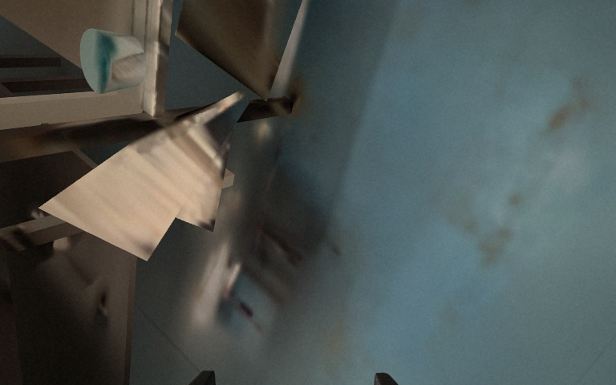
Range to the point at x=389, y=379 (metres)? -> 0.097 metres.
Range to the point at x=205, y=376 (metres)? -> 0.097 metres.
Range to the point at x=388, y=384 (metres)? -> 0.095 metres.
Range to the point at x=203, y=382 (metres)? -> 0.094 metres.
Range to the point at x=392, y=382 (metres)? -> 0.096 metres.
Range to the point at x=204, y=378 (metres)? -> 0.096 metres.
